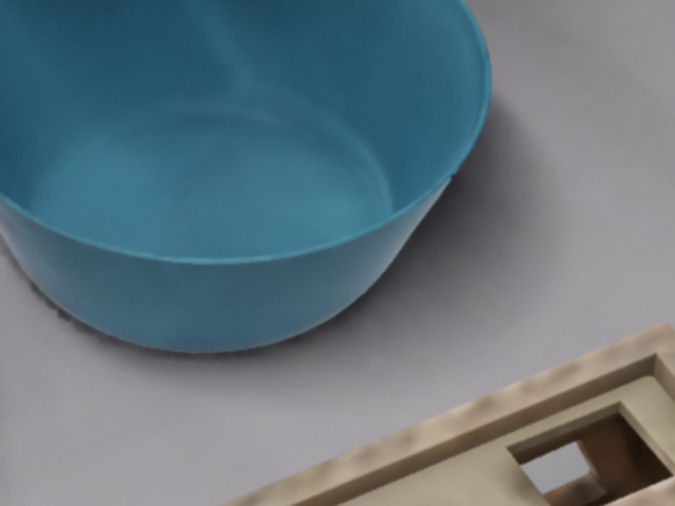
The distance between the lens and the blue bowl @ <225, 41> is 4.3 ft.
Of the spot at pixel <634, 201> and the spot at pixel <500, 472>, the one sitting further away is the spot at pixel <634, 201>.
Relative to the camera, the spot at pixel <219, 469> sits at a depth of 4.0 ft.
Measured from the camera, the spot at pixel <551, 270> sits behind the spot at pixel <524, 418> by 0.8 ft.
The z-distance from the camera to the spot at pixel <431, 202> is 4.0 ft.
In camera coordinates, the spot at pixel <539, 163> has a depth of 4.3 ft.
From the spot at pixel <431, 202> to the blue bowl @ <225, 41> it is 0.4 ft.
